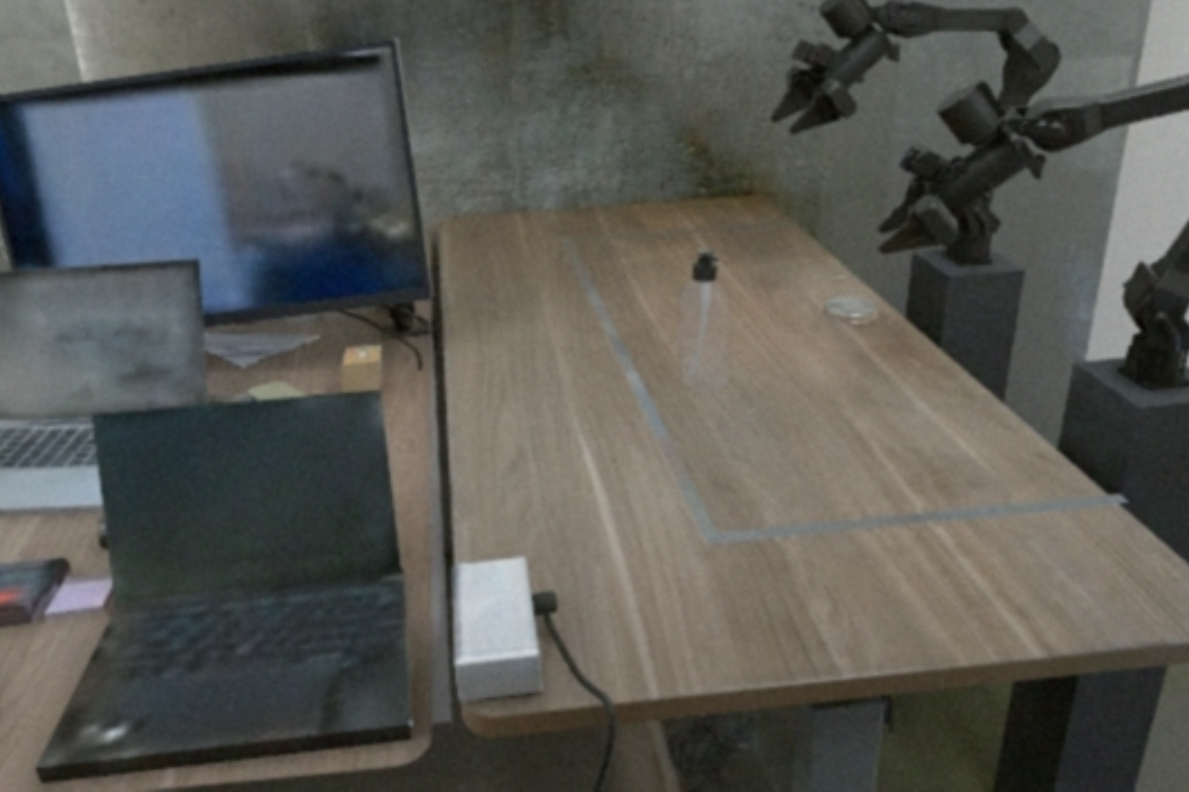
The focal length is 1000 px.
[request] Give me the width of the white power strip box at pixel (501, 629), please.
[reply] 7.2 centimetres
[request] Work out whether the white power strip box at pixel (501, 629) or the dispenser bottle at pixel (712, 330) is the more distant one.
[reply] the dispenser bottle
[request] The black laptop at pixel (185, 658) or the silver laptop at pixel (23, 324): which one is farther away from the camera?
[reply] the silver laptop
